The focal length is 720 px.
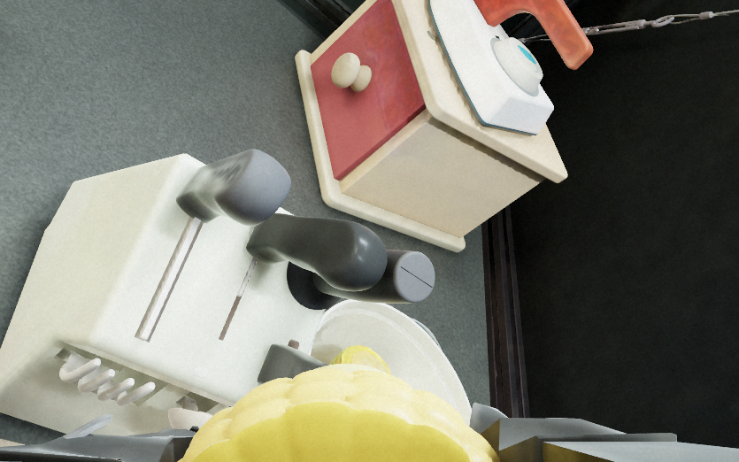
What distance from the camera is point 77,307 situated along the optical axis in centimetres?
22.7

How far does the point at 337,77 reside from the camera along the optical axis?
0.49m

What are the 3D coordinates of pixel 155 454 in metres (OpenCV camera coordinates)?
(-0.022, 0.023, 0.073)

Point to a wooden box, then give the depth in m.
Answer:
(424,127), 0.458 m

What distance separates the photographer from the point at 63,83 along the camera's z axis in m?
0.39

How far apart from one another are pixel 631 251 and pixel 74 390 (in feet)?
1.32

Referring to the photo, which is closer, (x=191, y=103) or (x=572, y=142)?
(x=191, y=103)

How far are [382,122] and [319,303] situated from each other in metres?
0.26

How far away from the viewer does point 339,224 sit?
0.20 metres

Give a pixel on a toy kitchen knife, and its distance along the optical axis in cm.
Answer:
(353,259), 18.9 cm

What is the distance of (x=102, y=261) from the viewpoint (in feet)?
0.76

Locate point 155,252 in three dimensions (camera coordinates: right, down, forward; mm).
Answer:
(-64, 6, 214)

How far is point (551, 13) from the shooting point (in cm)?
46.3

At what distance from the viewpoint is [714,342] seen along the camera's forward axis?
434mm

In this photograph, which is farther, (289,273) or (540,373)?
(540,373)

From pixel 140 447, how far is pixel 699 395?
0.42 m

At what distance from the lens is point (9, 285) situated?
0.31m

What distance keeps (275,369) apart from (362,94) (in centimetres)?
31.1

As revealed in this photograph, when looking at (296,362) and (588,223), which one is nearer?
(296,362)
